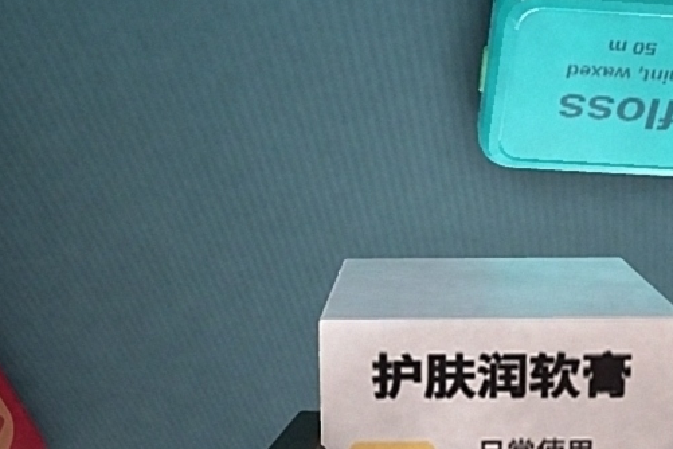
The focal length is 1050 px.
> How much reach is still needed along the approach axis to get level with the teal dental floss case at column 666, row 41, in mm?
74
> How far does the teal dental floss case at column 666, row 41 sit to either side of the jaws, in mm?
right by 35
